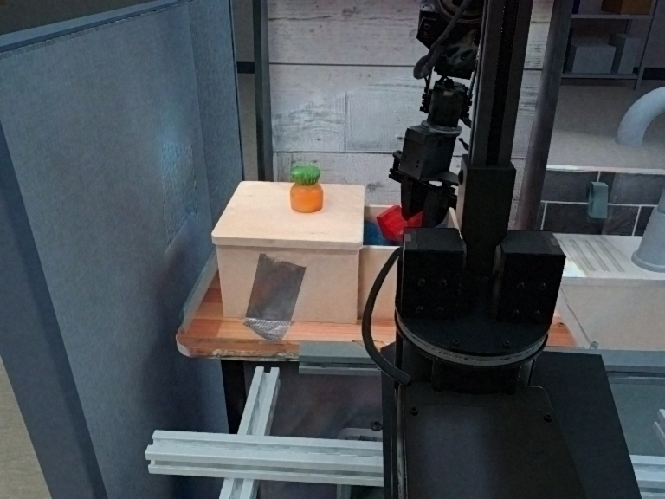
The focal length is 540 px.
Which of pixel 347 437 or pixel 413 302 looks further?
pixel 347 437

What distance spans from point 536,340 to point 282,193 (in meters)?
0.39

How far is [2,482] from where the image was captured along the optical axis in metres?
1.02

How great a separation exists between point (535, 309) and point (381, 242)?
1.042 feet

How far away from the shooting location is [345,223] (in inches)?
22.14

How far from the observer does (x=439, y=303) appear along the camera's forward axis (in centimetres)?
32.4

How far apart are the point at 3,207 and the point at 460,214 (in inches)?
11.21

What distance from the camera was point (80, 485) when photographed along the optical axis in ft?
1.53

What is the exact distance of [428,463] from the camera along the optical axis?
27.8cm

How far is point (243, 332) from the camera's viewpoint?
1.852ft

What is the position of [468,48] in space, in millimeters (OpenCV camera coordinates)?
(113, -167, 452)

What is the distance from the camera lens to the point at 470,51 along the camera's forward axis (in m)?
0.46

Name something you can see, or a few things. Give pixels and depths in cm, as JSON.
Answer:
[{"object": "tap spout", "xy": [637, 110], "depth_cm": 59.0}, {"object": "light wooden drawer cabinet", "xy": [287, 258], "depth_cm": 54.5}, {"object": "orange toy", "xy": [305, 200], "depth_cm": 57.0}]

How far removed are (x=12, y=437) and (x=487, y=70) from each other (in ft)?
4.01

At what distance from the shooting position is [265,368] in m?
0.57

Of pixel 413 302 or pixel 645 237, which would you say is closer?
pixel 413 302

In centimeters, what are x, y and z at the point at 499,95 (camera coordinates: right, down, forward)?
(8.7, -8.0, 28.2)

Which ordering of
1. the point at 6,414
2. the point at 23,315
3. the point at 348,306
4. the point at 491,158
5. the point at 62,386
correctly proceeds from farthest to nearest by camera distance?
1. the point at 6,414
2. the point at 348,306
3. the point at 62,386
4. the point at 23,315
5. the point at 491,158
